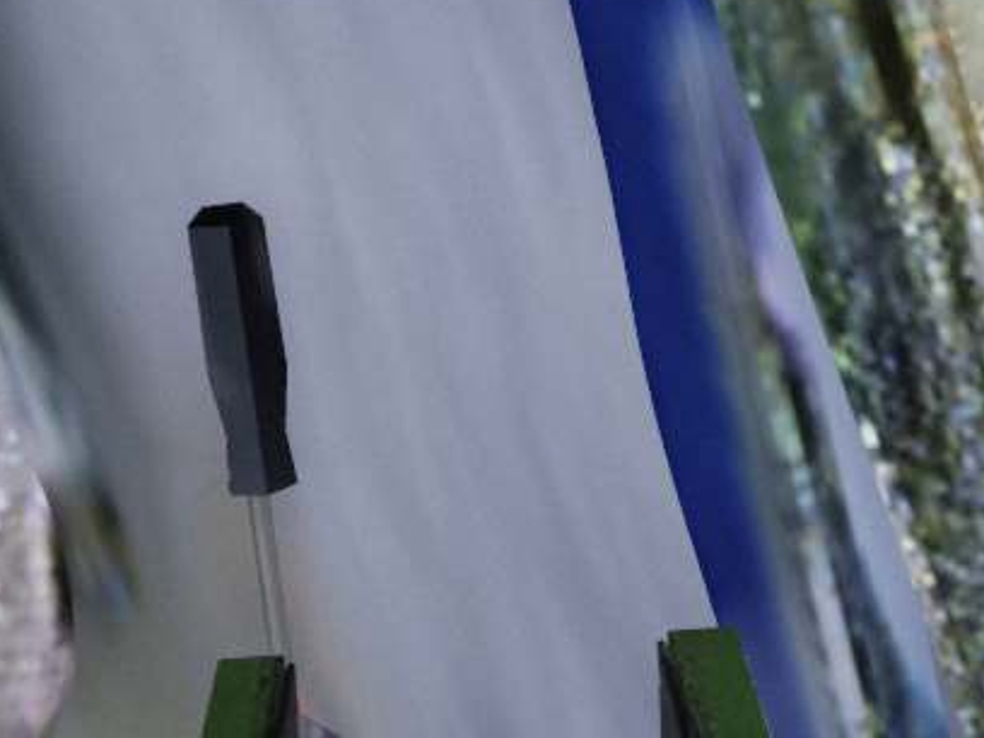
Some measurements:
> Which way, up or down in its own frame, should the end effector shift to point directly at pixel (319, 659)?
down
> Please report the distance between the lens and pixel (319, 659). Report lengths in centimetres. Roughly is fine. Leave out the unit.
27
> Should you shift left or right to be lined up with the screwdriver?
left
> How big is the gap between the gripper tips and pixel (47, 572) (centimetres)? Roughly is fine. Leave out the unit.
11
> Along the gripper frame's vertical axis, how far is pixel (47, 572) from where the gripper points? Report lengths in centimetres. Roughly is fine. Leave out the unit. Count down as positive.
3
